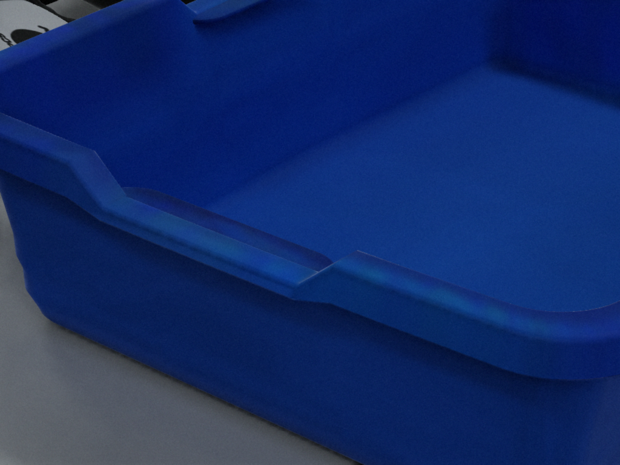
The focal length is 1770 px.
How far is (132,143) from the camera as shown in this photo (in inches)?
22.76

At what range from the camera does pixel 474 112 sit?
27.27 inches

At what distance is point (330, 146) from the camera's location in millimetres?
661

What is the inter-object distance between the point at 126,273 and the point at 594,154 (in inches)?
8.91

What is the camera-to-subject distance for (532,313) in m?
0.403

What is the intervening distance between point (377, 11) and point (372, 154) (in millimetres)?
57

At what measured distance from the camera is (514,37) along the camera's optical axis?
0.729 meters

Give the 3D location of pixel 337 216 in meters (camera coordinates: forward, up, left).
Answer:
(0.613, 0.006, -0.010)

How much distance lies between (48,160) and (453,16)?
271 mm

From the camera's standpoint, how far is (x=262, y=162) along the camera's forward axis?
24.97 inches

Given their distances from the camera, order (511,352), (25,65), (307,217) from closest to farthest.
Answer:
(511,352)
(25,65)
(307,217)

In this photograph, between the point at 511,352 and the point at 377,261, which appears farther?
the point at 377,261

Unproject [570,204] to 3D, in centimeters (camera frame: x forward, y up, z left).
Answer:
(62.2, 1.0, -9.1)

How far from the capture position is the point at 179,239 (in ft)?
1.500

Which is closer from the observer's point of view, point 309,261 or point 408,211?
point 309,261

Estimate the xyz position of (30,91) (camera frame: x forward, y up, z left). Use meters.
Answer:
(0.541, 0.043, 0.085)

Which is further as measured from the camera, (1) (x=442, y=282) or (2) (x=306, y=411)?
(2) (x=306, y=411)

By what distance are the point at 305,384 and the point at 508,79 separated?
282mm

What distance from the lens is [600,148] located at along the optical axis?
0.664 meters

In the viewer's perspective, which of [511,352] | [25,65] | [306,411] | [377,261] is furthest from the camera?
[25,65]

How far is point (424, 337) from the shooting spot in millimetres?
412

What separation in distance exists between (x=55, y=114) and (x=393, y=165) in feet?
0.486
